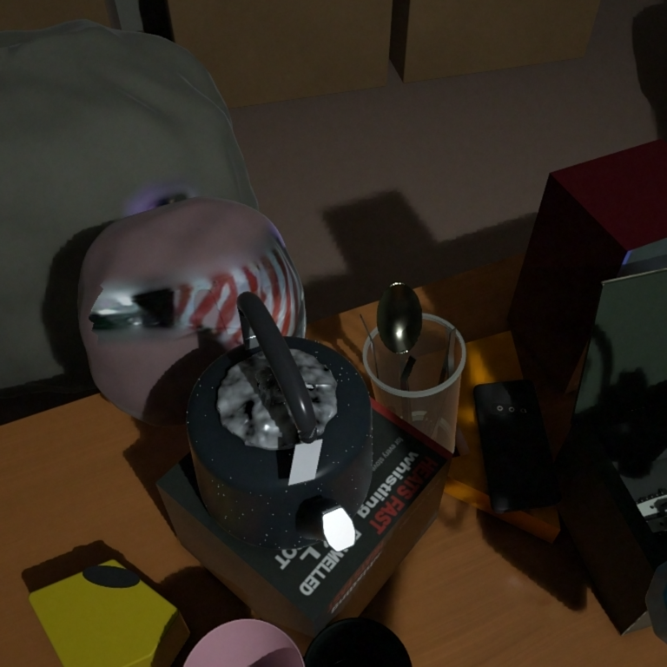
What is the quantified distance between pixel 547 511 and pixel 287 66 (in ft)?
5.343

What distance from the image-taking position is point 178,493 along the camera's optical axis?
63.7 centimetres

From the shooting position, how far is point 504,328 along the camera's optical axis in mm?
939

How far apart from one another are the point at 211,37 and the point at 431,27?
0.625 meters

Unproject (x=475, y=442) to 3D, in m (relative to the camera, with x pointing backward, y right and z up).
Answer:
(-0.789, 0.157, -0.120)

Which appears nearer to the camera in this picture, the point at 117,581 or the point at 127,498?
the point at 117,581

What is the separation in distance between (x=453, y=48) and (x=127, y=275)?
1728 millimetres

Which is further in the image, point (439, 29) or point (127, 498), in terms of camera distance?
point (439, 29)

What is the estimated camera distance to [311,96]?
211.6cm

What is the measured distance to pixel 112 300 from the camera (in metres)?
0.674

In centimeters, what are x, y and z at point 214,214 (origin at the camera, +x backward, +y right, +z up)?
(-72.0, -11.9, 12.0)

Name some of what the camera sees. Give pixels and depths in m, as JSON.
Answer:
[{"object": "black power bank", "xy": [522, 423], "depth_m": 0.793}, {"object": "big spoon", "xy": [398, 325], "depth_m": 0.718}, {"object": "black speckled kettle", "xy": [315, 471], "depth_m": 0.513}]

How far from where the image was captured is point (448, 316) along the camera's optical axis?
952 millimetres

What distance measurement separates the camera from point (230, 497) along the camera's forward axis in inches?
21.56

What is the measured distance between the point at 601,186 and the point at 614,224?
5.8cm

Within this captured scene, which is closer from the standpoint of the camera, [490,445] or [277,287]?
[277,287]

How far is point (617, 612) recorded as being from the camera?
694 millimetres

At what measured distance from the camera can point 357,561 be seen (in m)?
0.598
